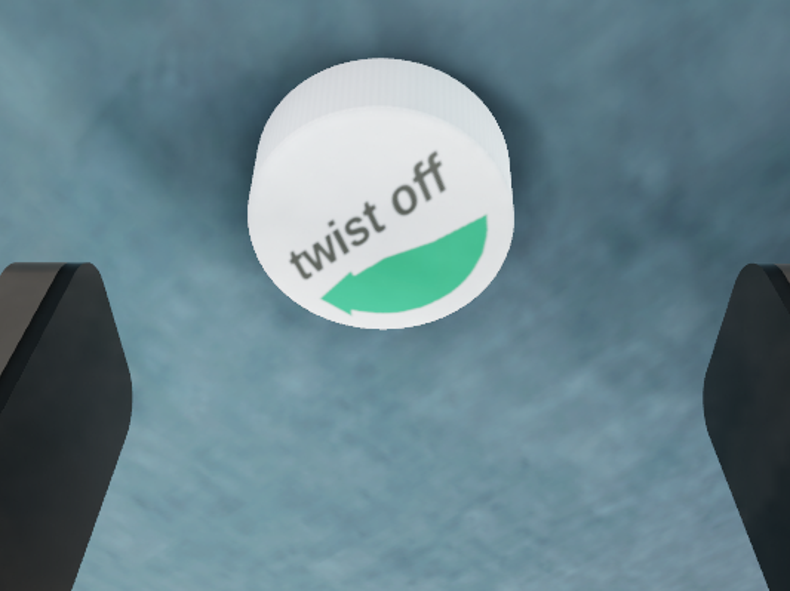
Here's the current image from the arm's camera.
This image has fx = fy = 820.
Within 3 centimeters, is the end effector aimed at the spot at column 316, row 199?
yes

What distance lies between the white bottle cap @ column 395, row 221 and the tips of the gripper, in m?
About 0.019 meters straight-line.

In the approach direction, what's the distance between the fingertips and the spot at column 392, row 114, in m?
It's 0.019 meters.

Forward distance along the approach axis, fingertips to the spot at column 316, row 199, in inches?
About 0.7 inches, forward only.

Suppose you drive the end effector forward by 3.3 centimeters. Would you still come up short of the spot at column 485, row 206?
no

